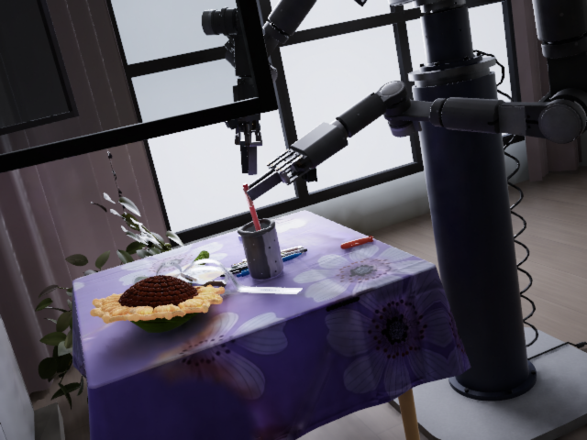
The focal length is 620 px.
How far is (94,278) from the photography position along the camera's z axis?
4.690ft

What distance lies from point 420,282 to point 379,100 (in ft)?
1.174

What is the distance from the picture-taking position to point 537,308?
1.929 metres

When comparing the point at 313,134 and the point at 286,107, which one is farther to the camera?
the point at 286,107

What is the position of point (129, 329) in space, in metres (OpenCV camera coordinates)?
(-0.286, 0.191, 1.089)

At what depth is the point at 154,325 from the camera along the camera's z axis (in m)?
1.008

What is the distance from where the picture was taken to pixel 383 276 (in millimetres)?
1090

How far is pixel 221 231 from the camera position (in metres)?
2.664

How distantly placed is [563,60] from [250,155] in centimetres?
69.0

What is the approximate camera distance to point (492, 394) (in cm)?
147.8

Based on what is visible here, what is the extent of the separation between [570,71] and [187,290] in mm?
733

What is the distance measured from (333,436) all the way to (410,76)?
86.7cm

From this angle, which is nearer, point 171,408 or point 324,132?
point 171,408

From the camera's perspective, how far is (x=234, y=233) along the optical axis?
156.0 cm

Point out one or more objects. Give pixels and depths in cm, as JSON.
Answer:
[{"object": "knitted sunflower", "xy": [171, 304], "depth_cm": 99.1}, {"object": "leafy houseplant", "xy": [65, 320], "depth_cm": 178.2}]

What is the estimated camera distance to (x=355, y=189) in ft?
9.460

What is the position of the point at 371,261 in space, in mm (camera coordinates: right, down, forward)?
(147, 78, 1171)
